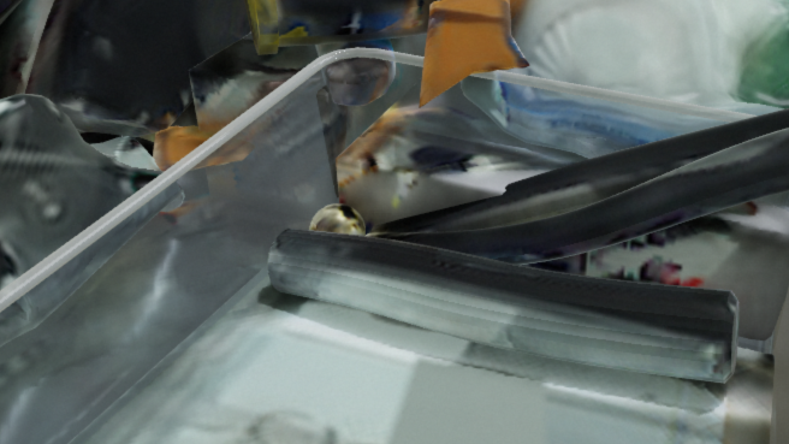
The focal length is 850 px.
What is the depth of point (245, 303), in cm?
23.9
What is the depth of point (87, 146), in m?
0.222
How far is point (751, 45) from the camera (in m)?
0.288
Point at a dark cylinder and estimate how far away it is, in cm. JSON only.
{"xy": [537, 320], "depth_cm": 20.7}
